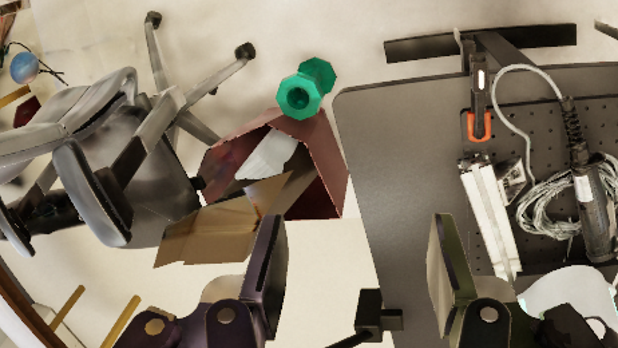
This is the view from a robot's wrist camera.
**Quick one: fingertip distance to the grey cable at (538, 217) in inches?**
16.2

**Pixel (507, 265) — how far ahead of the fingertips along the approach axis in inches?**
10.0

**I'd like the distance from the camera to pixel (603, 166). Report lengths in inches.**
16.4

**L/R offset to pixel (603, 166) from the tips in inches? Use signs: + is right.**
12.9

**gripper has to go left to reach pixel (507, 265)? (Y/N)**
N

